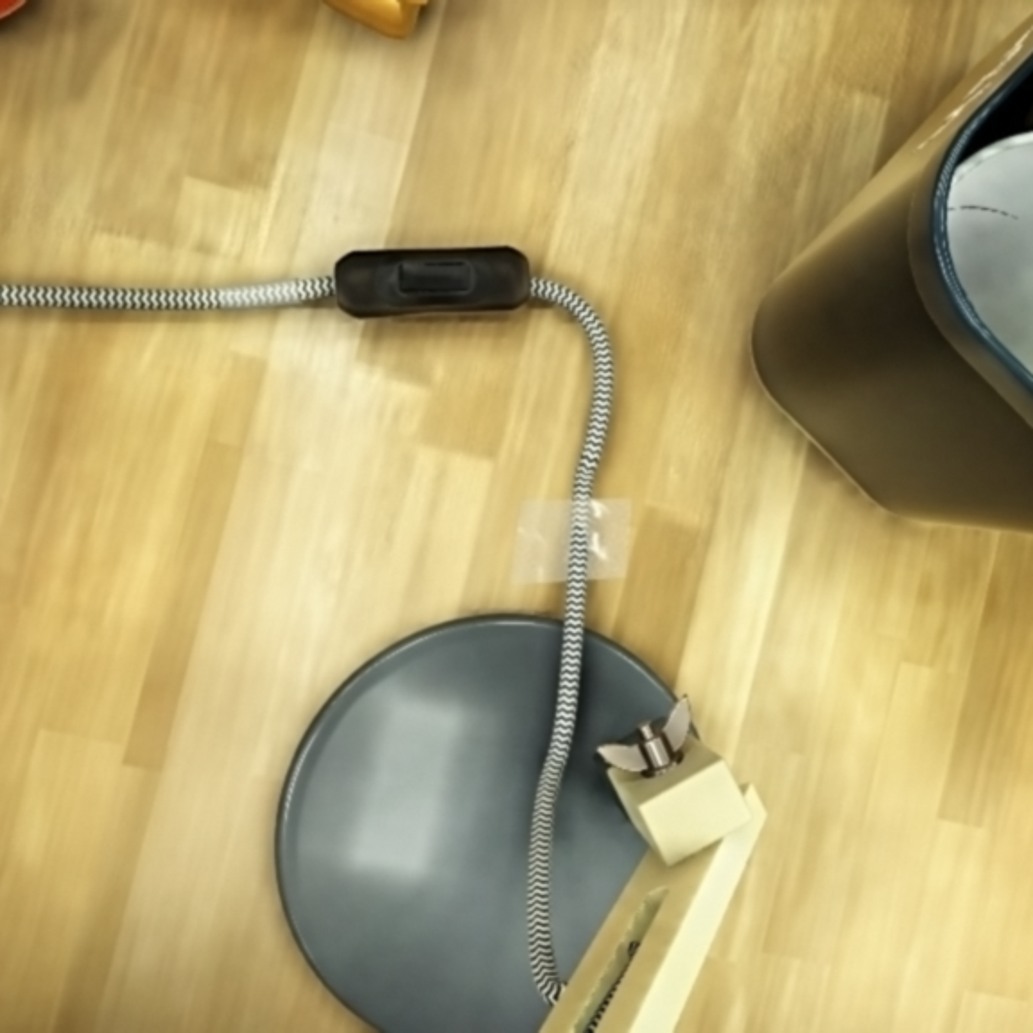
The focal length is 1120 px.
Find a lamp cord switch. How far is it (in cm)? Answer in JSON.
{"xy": [416, 287], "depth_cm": 36.1}
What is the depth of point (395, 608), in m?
0.38
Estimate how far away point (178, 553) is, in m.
0.37
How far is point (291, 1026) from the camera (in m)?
0.37
